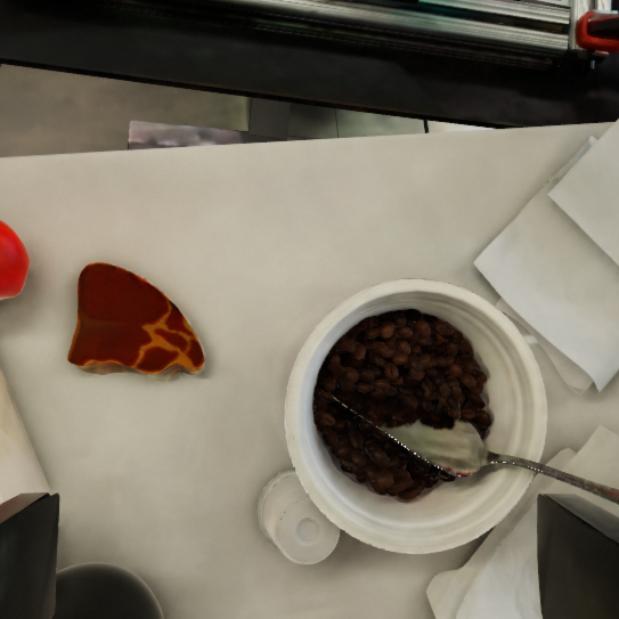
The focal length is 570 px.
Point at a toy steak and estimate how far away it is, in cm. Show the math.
Position in the image: (123, 315)
Opposite edges: (77, 315), (196, 331)
Size in pixels = sqrt((196 - 77)^2 + (331 - 315)^2) = 120 px
Actual size ≈ 7.2 cm
Distance = focal length * actual size / size in pixels = 570 * 7.2 / 120 = 34.2 cm
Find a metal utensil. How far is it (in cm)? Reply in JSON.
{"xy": [418, 431], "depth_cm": 34.5}
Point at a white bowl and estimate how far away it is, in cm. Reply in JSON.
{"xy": [499, 485], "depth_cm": 33.5}
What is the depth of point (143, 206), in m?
0.368
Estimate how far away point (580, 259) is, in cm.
39.6
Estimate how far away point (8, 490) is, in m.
0.299
